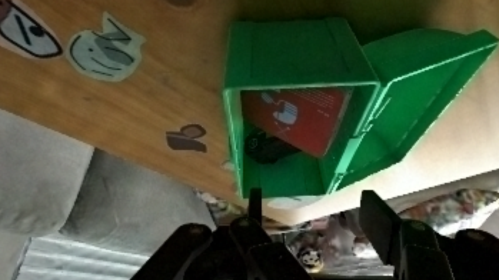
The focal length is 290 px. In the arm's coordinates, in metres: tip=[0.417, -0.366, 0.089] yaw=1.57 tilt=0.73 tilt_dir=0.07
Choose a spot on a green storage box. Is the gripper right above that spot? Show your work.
Green storage box: pixel (413, 85)
Going straight down, the gripper lands at: (298, 128)
Gap right in the picture ≈ 0.092 m
Gap up in the picture ≈ 0.000 m
Picture right, in the arm's axes = (cos(yaw), sin(yaw)) = (cos(1.57), sin(1.57)) = (0.001, 1.000)
Picture up, in the arm's axes = (-sin(yaw), cos(yaw)) = (-1.000, 0.001)
Move = gap right × picture right + gap up × picture up = 0.092 × (0.001, 1.000) + 0.000 × (-1.000, 0.001) = (0.000, 0.092) m
Target = tip + move = (0.417, -0.366) + (0.000, 0.092) = (0.417, -0.274) m
Length of the move = √(0.000² + 0.092²) = 0.092 m
Lined up (within 0.02 m)? 0.092 ≥ 0.02, so no
